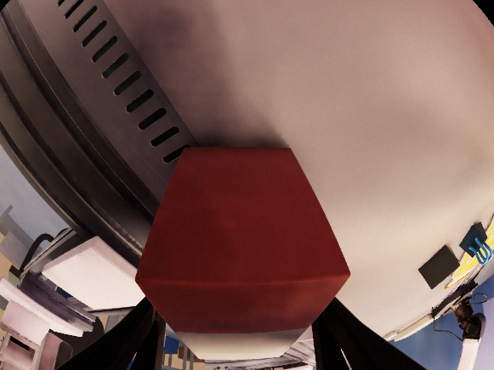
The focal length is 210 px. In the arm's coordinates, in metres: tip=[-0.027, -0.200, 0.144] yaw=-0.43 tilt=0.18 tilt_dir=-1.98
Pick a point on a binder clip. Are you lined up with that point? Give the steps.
Binder clip: pixel (469, 241)
Where the gripper would land: (236, 230)
Error right in the image ≈ 0.303 m
Error up in the image ≈ -0.034 m
Image right, in the arm's axes = (cos(yaw), sin(yaw)) = (cos(-0.43), sin(-0.43)) = (0.909, -0.417)
Image up, in the arm's axes = (-sin(yaw), cos(yaw)) = (0.417, 0.909)
Move = error right * image right + error up * image up = 0.303 * (0.909, -0.417) + (-0.034) * (0.417, 0.909) = (0.261, -0.157) m
Goal = tip + move = (-0.027, -0.200) + (0.261, -0.157) = (0.234, -0.357) m
Length of the move = sqrt(0.261^2 + (-0.157)^2) = 0.305 m
Lined up (within 0.02 m)? 0.305 >= 0.02, so no
